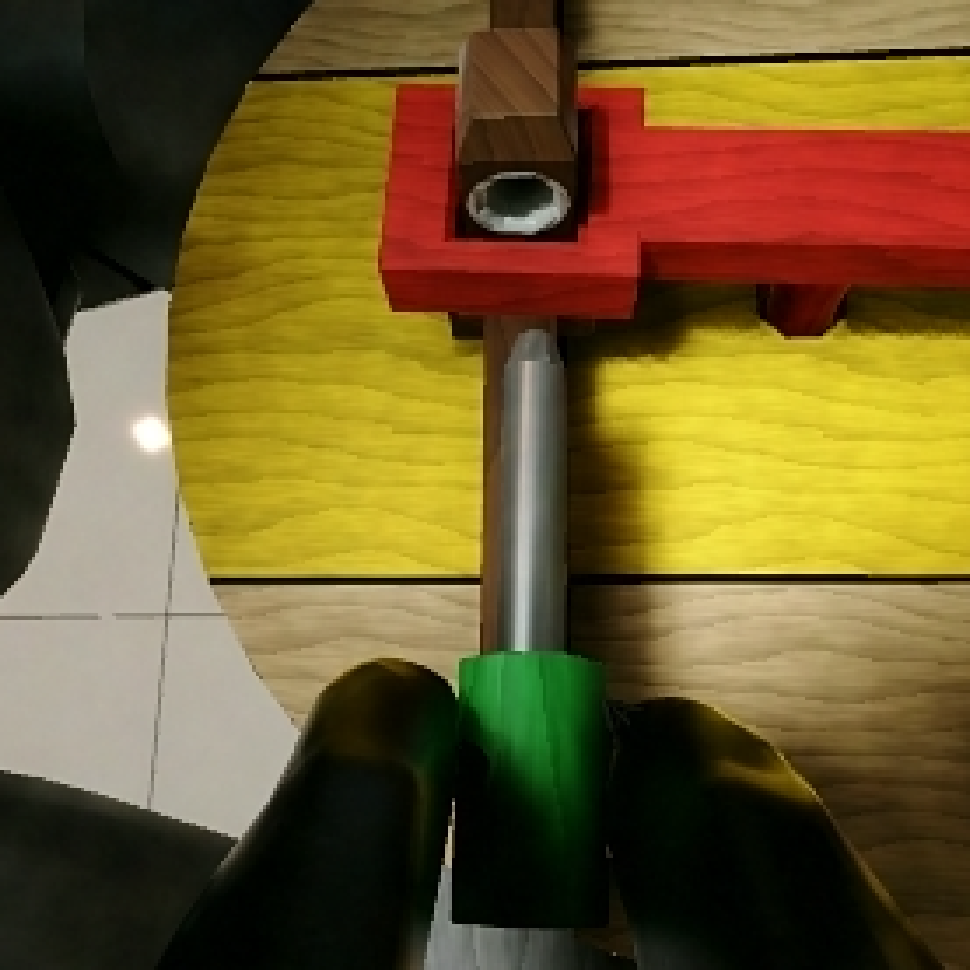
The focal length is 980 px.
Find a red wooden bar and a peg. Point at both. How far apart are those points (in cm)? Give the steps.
Red wooden bar: at (800, 243), depth ≈ 12.2 cm
Peg: at (523, 817), depth ≈ 9.1 cm
Offset across the image ≈ 7.3 cm
Depth offset = 12.2 - 9.1 = 3.1 cm
Straight-line distance = sqrt(offset across the image^2 + depth offset^2) = sqrt(7.3^2 + 3.1^2) = 7.9 cm
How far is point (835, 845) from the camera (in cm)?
6.8
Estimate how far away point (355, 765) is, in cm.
7.2
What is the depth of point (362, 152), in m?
0.163
